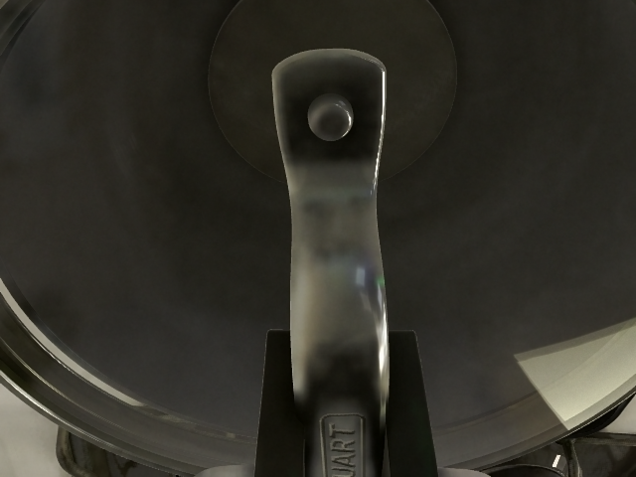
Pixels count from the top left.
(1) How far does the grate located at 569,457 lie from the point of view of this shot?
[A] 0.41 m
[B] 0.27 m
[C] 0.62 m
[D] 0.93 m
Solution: [A]
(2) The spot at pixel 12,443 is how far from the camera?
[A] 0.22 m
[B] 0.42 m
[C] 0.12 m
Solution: [B]
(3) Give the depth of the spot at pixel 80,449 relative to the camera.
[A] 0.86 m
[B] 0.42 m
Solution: [B]
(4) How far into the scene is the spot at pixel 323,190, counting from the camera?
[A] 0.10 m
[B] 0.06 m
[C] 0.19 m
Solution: [A]
